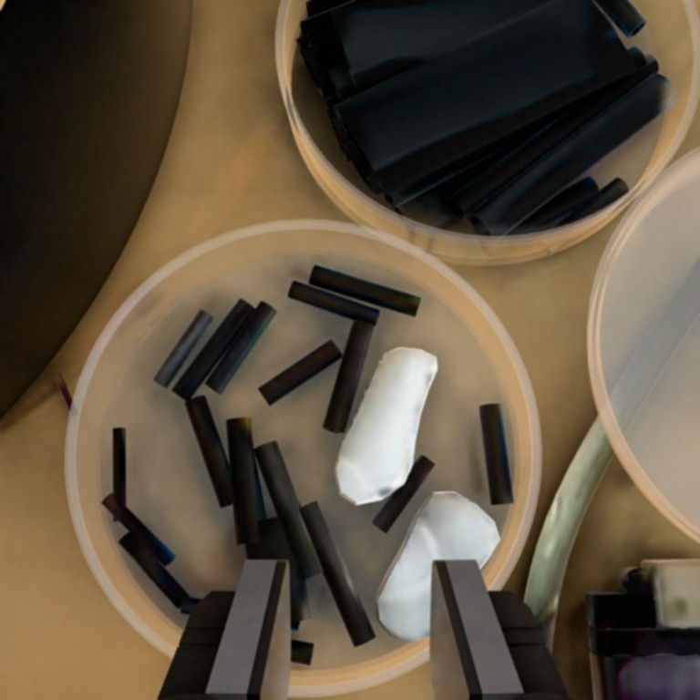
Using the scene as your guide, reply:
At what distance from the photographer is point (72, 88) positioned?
0.460 feet

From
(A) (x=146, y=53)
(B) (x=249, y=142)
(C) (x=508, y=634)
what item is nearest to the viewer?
(C) (x=508, y=634)

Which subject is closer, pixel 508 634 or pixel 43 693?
pixel 508 634

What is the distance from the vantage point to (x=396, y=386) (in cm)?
16.9

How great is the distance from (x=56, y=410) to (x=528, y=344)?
104mm

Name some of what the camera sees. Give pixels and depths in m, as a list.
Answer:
- small white chunk [386, 447]: 0.167 m
- short black sleeve [503, 488]: 0.168 m

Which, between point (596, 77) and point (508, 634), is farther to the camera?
point (596, 77)

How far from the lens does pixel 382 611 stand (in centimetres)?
15.9

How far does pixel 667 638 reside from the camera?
0.519 ft

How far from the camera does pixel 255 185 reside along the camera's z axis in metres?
0.191

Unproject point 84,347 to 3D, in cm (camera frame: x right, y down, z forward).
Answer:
(-5.8, -0.1, 18.3)

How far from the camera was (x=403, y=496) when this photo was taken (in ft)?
0.554

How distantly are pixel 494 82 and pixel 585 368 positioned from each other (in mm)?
65

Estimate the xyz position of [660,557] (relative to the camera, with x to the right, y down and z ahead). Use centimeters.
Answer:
(6.4, 4.3, 17.3)

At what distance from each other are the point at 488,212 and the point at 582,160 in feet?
0.081

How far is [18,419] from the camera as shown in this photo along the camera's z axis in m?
0.179

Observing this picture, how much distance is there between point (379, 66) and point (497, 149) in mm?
31

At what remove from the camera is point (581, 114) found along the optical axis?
182 mm
